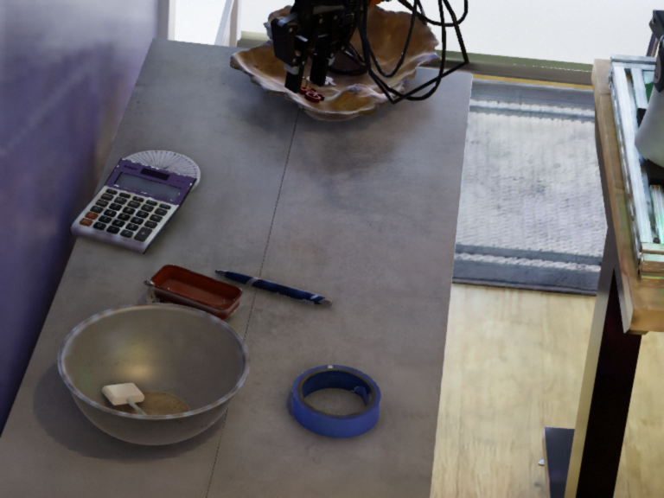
From where this photo was taken, how far away is the blue tape roll at pixel [319, 421]? -> Somewhere near 215 cm.
From where this photo was taken, how far away is the metal bowl at pixel [186, 381]? -> Somewhere near 220 cm.
From where this photo was taken, how far away is the calculator at pixel [143, 192]? -> Somewhere near 249 cm.
